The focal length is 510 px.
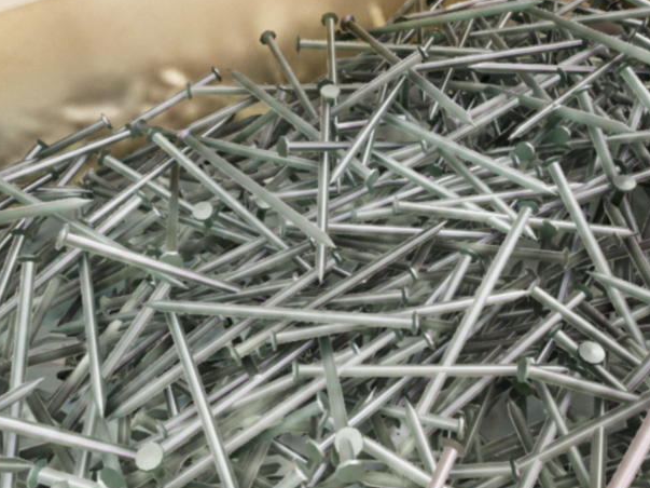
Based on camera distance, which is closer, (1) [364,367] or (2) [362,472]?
(2) [362,472]

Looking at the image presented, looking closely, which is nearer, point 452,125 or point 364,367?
point 364,367

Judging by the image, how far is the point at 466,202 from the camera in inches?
6.16

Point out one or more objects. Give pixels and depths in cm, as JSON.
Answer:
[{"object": "loose nail", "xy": [384, 260], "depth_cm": 14.6}]

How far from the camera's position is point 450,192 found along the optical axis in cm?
15.9

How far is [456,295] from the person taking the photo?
0.157m

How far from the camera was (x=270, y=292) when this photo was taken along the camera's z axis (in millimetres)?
145

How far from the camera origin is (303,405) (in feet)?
0.449

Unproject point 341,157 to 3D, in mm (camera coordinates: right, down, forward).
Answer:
(5, -27, 160)

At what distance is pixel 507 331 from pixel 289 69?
4.63 inches

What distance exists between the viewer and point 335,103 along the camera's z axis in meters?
0.174

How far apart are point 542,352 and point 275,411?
75mm

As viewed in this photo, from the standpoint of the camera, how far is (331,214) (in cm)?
17.0

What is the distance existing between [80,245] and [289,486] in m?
0.075

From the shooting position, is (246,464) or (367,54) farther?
(367,54)

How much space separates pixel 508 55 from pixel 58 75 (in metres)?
0.153

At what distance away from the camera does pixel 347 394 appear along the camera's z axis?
138 millimetres

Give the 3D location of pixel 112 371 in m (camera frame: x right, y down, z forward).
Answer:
(-0.057, 0.034, 0.134)
